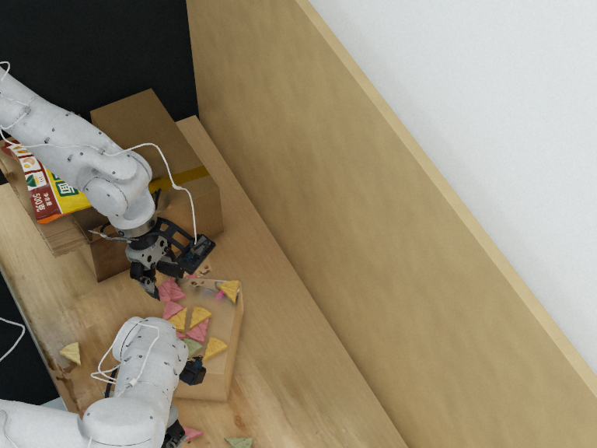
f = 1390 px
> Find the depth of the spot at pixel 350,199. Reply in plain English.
The distance between the lens and the spot at pixel 350,199 is 2.21 m.
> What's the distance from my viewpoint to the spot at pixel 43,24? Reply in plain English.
Along the camera's viewing axis, the spot at pixel 43,24 is 2.62 m out.
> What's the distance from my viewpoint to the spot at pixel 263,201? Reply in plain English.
From the viewpoint of this photo, the spot at pixel 263,201 is 2.72 m away.
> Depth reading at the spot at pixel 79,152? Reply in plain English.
The spot at pixel 79,152 appears at a camera distance of 2.27 m.
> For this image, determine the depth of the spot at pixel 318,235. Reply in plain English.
The image puts the spot at pixel 318,235 at a depth of 2.45 m.
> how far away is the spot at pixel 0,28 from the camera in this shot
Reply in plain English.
The distance from the camera to the spot at pixel 0,28 comes out to 2.58 m.
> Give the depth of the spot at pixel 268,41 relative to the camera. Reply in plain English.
The camera sees the spot at pixel 268,41 at a depth of 2.31 m.
